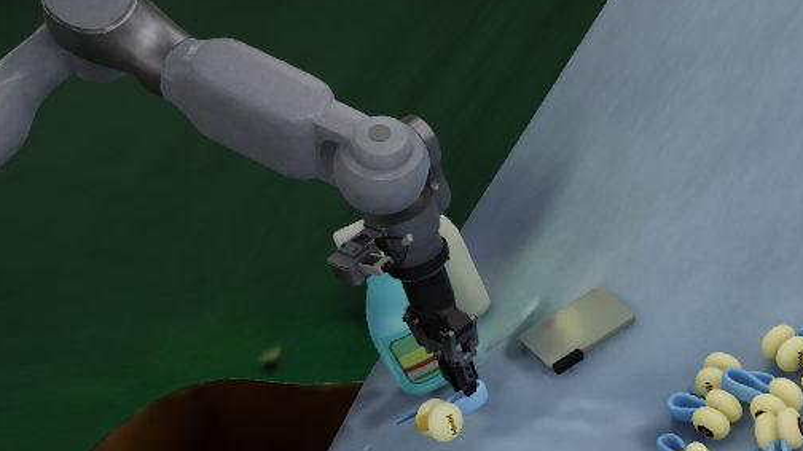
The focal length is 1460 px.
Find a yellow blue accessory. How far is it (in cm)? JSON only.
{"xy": [442, 427], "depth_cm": 157.7}
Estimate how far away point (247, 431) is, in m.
2.33
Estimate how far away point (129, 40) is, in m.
1.50
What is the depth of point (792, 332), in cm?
160.8
